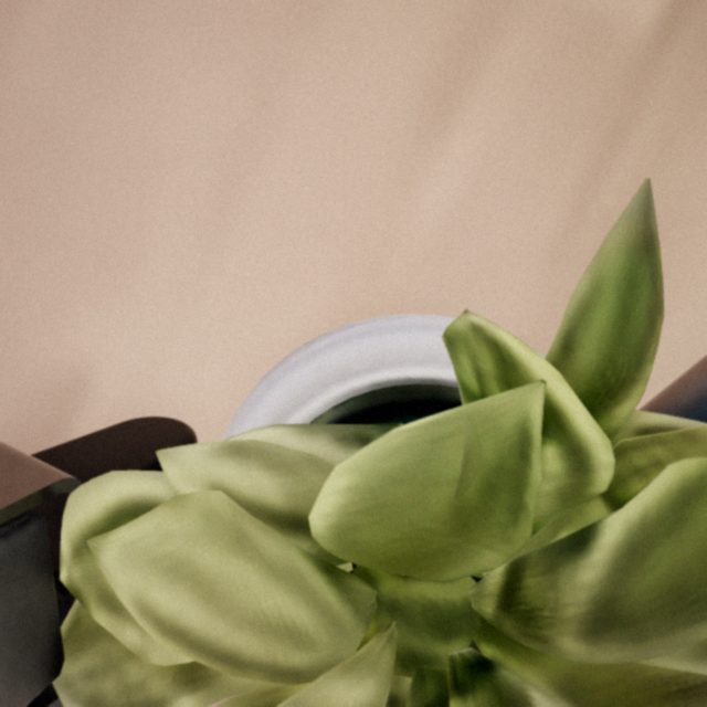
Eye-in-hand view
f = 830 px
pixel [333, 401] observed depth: 12cm.
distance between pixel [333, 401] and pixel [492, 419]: 4cm.
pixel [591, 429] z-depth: 8cm.
